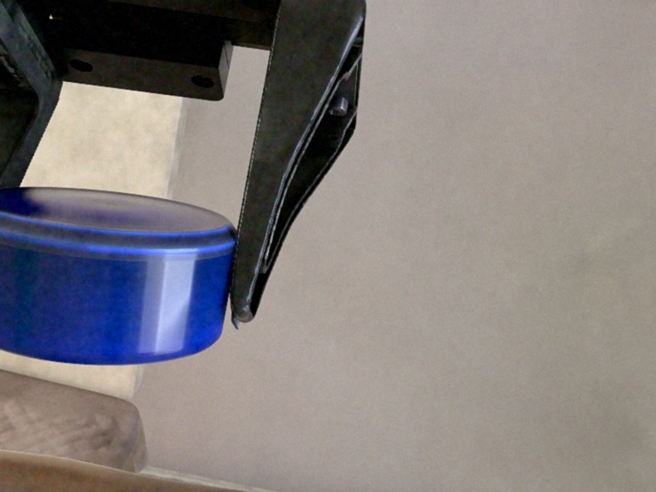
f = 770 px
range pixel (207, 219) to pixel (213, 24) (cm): 6
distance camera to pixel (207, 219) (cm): 19
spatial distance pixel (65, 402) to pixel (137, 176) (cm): 32
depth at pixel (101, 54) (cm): 22
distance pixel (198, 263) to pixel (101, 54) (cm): 9
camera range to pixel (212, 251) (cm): 17
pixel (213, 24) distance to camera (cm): 21
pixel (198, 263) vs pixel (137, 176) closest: pixel (198, 263)
